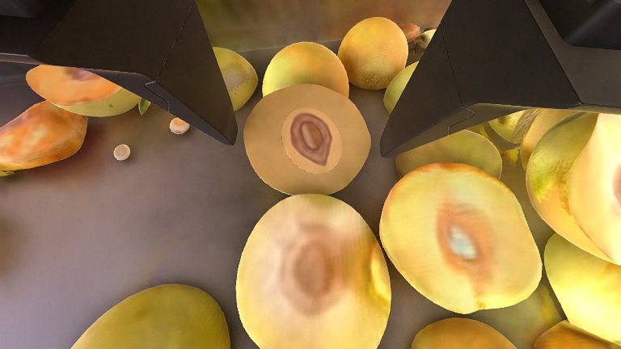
Q1. distance from the halved fruit at pixel column 458, row 258 to pixel column 270, row 106 in cm? Round it.
A1. 11

Q2. What's the depth of the halved fruit at pixel column 458, row 258 in this frame in cm? Round it.
A2. 9

Q3. Depth ordering question: pixel column 270, row 106 in front of pixel column 244, row 62 relative to the camera?
A3. yep

Q4. I'd like the distance from the camera to pixel column 436, row 94. Report lengths in cm. Round it.
A4. 7

Q5. How far away from the viewer does pixel column 69, row 97 sit in cm? Round it.
A5. 11

Q6. Find the distance between pixel column 436, row 45 and pixel column 244, row 62. Report lengths in cm. Round it.
A6. 12

